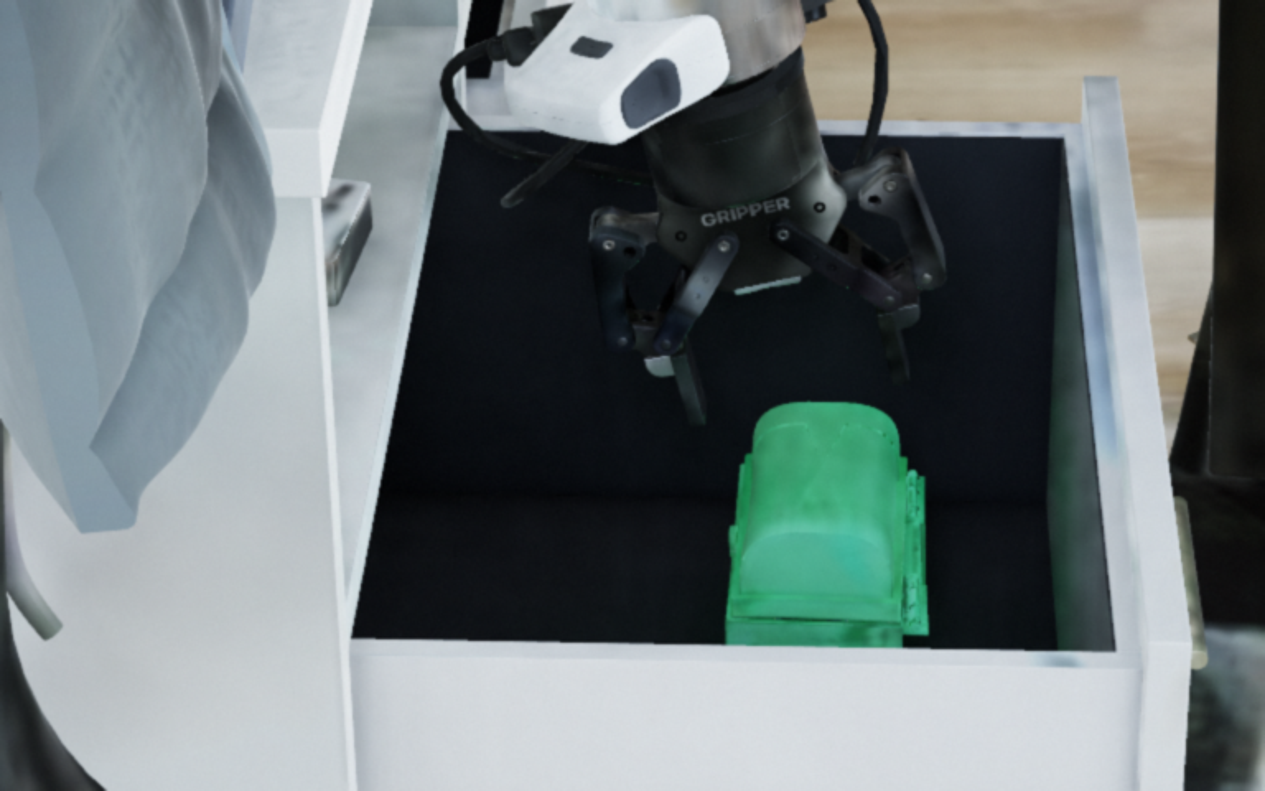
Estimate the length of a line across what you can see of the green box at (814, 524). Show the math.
Real size ≈ 8.9 cm
Edge pixels: (734, 523), (925, 526)
Size in the image = √((925 - 734)² + (526 - 523)²) = 191 px
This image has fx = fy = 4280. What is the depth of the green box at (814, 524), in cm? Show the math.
Distance from the camera = focal length × real size / size in the image = 4280 × 8.9 / 191 = 199.4 cm
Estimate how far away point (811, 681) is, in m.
1.59
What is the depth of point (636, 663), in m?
1.58
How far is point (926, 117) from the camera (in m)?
2.83
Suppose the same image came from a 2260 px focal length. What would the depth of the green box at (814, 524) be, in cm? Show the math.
Distance from the camera = focal length × real size / size in the image = 2260 × 8.9 / 191 = 105.3 cm
